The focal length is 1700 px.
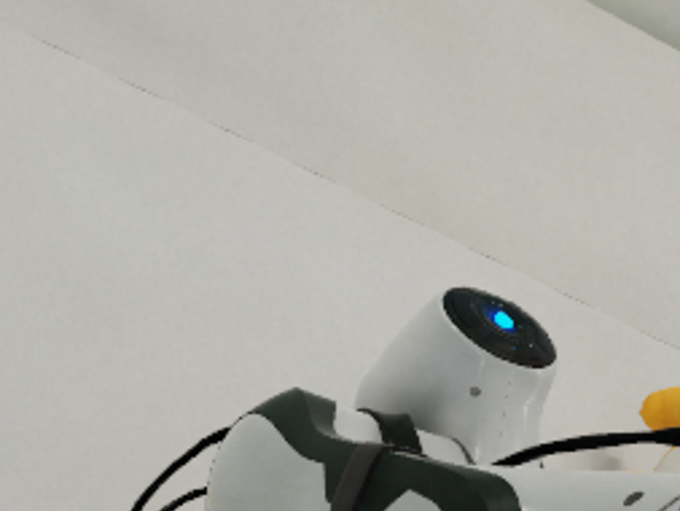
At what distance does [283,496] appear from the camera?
0.793 meters

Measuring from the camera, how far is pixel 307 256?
4.908 ft

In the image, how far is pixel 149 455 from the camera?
49.08 inches

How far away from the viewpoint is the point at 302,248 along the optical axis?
150.0cm

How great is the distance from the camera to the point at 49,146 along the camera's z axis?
1.429 metres

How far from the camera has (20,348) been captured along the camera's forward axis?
125.8 cm

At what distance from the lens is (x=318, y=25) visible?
1770 millimetres

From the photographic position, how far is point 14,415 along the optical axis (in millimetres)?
1212

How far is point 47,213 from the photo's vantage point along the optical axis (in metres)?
1.372
